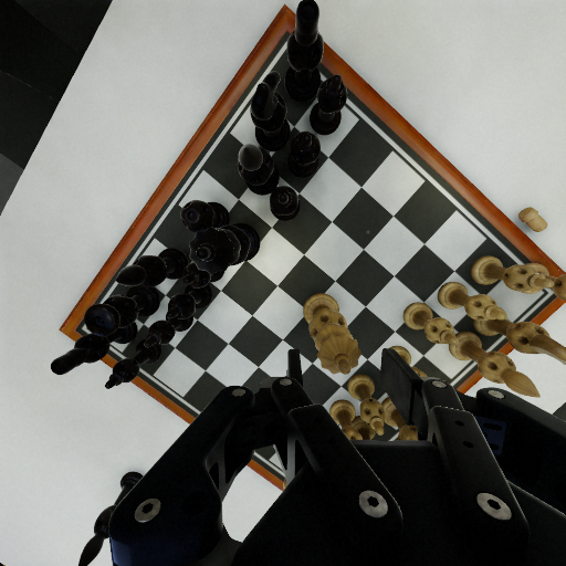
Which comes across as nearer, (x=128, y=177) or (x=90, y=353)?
(x=90, y=353)

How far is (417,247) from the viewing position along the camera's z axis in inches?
10.09

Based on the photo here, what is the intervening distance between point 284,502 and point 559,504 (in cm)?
8.7

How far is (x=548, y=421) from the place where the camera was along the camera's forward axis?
89 millimetres

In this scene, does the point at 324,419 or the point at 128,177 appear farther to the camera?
the point at 128,177

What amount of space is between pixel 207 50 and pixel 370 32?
0.467 ft

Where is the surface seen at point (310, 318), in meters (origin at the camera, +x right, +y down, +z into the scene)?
(0.026, 0.034, 0.263)

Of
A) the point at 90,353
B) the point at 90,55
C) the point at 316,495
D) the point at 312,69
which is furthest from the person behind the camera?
the point at 90,55

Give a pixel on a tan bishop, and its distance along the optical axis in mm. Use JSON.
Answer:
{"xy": [494, 369], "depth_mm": 221}

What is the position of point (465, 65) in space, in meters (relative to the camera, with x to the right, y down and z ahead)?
(0.158, -0.188, 0.237)

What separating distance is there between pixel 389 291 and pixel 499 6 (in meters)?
0.253

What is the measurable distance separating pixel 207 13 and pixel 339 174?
17.7 cm

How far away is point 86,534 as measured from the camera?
0.352 meters

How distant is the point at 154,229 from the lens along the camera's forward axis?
26.1 centimetres

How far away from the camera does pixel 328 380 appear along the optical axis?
0.286 meters

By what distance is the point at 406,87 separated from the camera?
24.2cm

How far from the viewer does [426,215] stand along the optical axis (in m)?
0.250

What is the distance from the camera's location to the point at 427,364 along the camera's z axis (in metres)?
0.279
